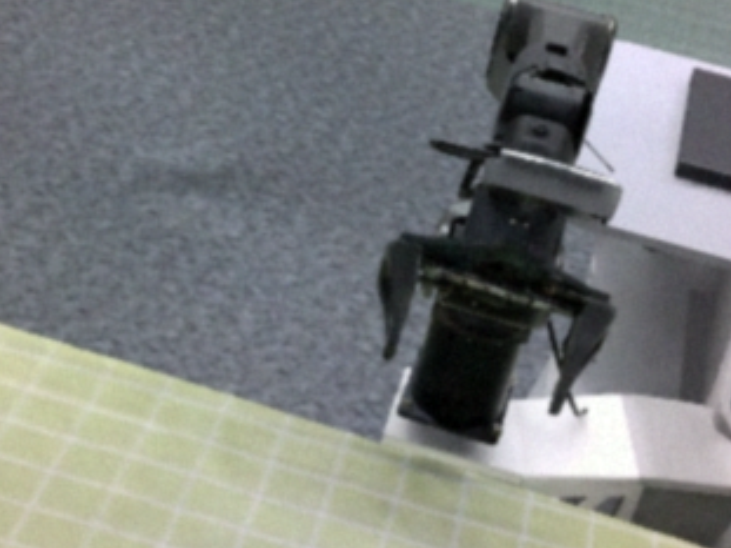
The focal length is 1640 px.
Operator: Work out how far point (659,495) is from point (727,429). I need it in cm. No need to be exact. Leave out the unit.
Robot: 8
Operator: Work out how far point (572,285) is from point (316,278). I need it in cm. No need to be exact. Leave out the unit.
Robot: 175
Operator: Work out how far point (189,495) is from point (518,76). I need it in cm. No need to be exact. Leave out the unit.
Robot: 39
